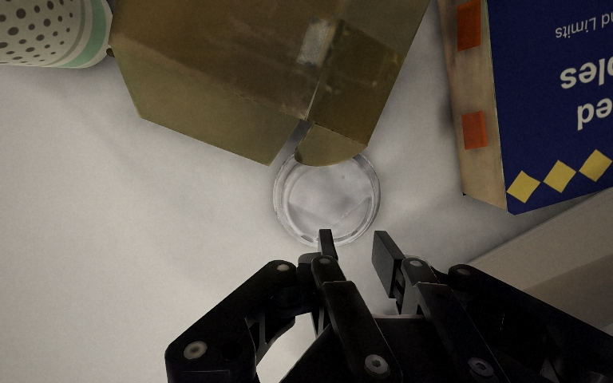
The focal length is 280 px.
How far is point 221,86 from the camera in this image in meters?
0.153

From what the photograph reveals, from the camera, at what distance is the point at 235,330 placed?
0.081m

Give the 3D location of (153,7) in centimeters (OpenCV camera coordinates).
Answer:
(-8.1, -9.8, 14.6)

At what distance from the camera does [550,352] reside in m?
0.085

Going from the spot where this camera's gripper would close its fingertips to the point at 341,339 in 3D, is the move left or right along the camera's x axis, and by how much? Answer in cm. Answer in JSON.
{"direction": "left", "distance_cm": 1.8}

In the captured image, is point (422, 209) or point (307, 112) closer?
point (307, 112)

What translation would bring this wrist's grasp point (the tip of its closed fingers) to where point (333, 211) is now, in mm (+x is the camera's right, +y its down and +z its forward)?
(-6, -16, 47)

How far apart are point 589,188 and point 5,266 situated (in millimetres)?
460

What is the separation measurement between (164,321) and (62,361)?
0.356ft

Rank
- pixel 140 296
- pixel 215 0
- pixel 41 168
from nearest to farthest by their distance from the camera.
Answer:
pixel 215 0, pixel 41 168, pixel 140 296

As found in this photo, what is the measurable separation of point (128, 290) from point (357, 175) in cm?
22.4

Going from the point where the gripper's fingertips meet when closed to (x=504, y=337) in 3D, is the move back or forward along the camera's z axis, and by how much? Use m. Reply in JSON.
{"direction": "back", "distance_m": 0.067}

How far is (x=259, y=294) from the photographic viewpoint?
0.098m

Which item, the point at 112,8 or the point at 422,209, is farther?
the point at 422,209

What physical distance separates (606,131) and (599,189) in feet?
0.134

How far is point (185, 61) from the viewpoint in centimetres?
15.1

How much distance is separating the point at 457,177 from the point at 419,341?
18.8cm

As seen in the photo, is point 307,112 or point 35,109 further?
point 35,109

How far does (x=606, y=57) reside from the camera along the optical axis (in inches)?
6.78

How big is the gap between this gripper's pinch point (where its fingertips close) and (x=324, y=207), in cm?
5.1

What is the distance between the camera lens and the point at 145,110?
0.169 metres

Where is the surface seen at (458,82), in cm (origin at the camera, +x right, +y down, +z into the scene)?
(11.1, -7.9, 20.1)

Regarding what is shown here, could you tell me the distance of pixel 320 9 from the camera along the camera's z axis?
14.0cm

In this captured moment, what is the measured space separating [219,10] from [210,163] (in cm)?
10.9

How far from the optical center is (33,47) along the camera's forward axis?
137 millimetres

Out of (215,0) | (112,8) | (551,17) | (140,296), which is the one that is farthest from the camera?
(140,296)

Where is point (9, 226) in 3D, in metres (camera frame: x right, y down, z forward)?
(-0.241, 0.028, 0.224)
